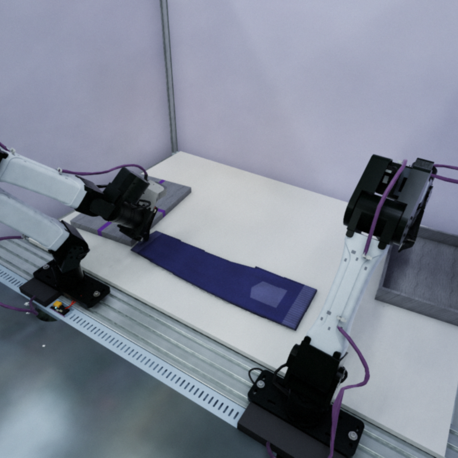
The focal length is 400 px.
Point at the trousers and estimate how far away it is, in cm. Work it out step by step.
Location: (202, 268)
Opposite edges: (137, 242), (307, 310)
Size in pixels = √((307 − 137)² + (310 − 242)²) = 183 px
True size ≈ 49.2 cm
Distance from the camera = focal length × true size ÷ size in pixels = 400 × 49.2 ÷ 183 = 107.5 cm
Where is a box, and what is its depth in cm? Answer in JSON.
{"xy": [422, 270], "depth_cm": 105.9}
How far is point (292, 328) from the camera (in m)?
0.886
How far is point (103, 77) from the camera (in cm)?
124.9
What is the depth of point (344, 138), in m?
1.256
